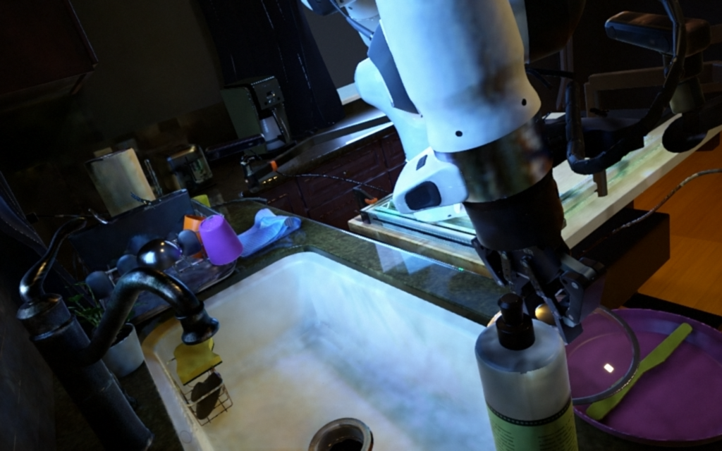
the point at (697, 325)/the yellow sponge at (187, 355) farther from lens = The yellow sponge at (187, 355)
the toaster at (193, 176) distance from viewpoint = 185.6 centimeters
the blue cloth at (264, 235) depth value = 115.2 centimeters
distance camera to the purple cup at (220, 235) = 92.1 centimeters
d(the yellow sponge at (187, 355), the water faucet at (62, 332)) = 39.3 centimeters
